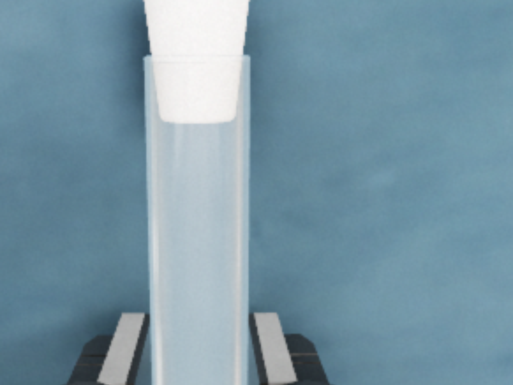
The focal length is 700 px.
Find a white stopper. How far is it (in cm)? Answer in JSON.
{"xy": [171, 13], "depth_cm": 12.9}
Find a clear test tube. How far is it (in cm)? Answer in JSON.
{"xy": [210, 129], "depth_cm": 13.2}
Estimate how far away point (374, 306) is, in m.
0.164
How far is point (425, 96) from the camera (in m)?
0.153
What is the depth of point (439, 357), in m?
0.166
